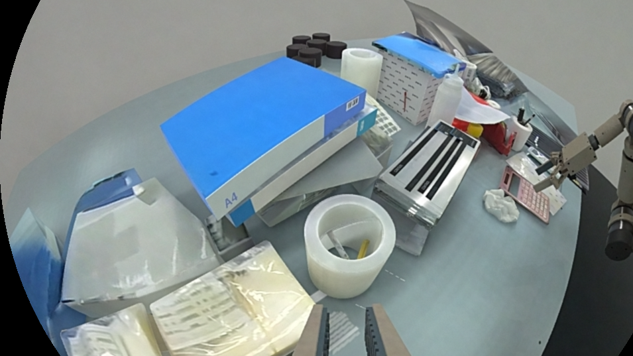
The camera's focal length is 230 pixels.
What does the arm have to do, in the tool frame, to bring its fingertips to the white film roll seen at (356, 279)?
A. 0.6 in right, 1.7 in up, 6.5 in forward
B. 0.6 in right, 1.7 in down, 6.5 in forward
B
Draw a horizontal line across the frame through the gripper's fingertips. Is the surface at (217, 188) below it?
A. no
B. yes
A
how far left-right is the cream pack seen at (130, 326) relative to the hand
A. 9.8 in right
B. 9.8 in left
B
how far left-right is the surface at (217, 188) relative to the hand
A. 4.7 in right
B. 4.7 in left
B
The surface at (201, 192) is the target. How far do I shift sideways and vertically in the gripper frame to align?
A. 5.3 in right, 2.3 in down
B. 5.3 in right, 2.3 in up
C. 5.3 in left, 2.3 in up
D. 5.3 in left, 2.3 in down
C
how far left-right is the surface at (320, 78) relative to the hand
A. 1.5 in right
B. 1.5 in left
B
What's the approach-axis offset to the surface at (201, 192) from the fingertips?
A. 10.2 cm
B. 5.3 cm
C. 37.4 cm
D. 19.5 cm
A
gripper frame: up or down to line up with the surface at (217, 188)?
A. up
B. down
A
